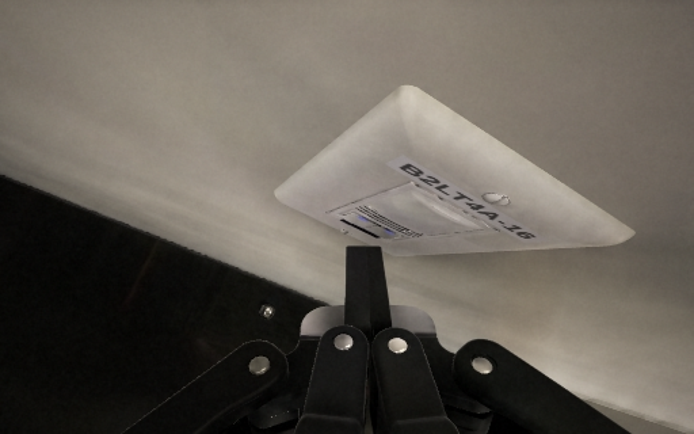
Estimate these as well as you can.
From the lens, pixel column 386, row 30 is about 0.064 metres away.
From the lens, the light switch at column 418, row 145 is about 0.085 metres away.
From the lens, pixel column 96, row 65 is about 0.120 metres away.
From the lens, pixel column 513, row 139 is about 0.080 metres away.
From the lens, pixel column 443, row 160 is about 0.087 metres away.
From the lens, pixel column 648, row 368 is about 0.271 metres away.
